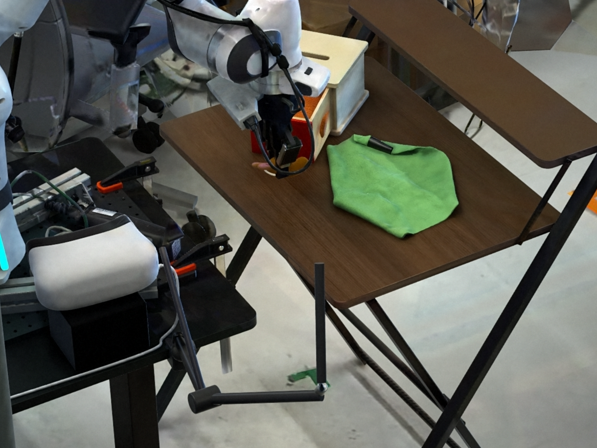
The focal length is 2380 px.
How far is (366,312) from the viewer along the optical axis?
4.955 metres

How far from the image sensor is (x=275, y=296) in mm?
5006

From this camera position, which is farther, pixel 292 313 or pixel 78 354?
pixel 292 313

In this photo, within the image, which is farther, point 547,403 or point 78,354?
point 547,403

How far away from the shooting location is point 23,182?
4.031 metres

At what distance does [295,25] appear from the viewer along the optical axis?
12.633 ft

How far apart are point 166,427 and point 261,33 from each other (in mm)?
1138

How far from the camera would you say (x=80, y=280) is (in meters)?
3.539

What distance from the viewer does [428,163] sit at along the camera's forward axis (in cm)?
414.4

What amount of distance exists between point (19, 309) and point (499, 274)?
5.246ft

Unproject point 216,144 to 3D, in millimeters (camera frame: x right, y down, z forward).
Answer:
(-145, -141, 4219)

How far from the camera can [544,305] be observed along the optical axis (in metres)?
4.965

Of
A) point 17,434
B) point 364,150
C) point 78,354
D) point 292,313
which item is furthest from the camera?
point 292,313

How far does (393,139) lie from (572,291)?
93.1 cm

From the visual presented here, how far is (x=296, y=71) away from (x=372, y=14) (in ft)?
1.528

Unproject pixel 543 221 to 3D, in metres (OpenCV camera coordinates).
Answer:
(0.411, -0.004, 4.002)

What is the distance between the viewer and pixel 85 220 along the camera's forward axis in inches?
150.61

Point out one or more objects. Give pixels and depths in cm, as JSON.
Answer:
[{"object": "headset", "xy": [73, 261], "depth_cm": 354.7}, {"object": "green cloth", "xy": [376, 195], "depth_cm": 405.9}, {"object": "white cable", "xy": [113, 364], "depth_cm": 361.8}]
